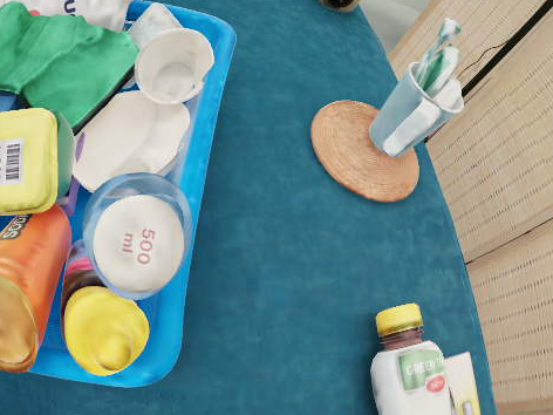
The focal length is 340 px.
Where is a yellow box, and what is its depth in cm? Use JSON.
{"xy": [6, 148], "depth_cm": 16.5}
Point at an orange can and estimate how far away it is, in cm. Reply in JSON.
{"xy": [24, 286], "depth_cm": 11.9}
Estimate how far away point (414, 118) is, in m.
0.307
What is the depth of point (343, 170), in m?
0.378
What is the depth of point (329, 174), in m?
0.374
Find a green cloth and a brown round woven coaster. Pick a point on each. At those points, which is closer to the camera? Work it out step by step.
Green cloth: at (29, 53), depth ≈ 20.9 cm
Brown round woven coaster: at (332, 123), depth ≈ 40.7 cm
Compare the depths: 20.9 < 40.7
Closer to the camera: green cloth
